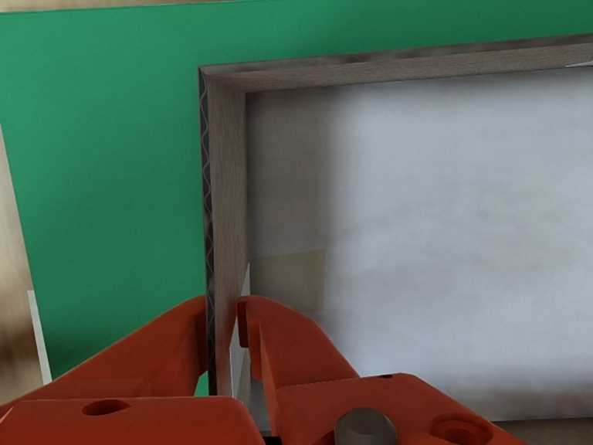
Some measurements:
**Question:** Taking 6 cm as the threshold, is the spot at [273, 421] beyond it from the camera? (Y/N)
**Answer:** Y

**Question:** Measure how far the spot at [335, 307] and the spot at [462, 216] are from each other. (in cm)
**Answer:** about 4.6 cm

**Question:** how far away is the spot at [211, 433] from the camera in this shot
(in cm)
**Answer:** about 4.2 cm

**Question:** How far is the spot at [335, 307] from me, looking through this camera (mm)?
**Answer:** about 150 mm

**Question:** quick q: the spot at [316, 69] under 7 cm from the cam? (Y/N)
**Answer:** N

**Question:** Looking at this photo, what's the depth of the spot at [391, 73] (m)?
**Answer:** about 0.109 m

